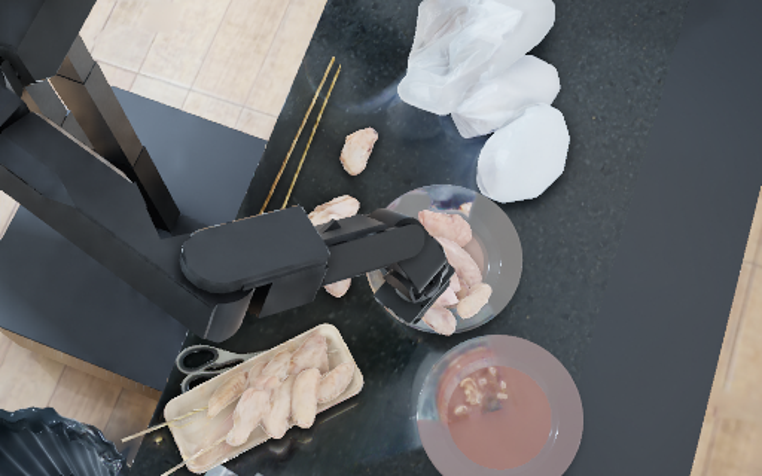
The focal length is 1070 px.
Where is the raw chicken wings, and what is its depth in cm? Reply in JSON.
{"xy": [252, 403], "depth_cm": 149.4}
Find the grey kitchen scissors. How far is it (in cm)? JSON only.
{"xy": [222, 357], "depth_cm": 156.3}
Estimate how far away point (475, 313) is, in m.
1.55
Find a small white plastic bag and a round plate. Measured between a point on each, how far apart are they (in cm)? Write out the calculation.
Small white plastic bag: at (512, 171), depth ≈ 161.4 cm
Round plate: at (485, 219), depth ≈ 160.8 cm
Gap in the image plane ≈ 8.3 cm
Depth gap = 161.4 − 160.8 = 0.6 cm
Total distance = √(gap in the image plane² + depth gap²) = √(8.3² + 0.6²) = 8.3 cm
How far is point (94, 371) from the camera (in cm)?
234.4
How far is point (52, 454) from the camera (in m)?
2.08
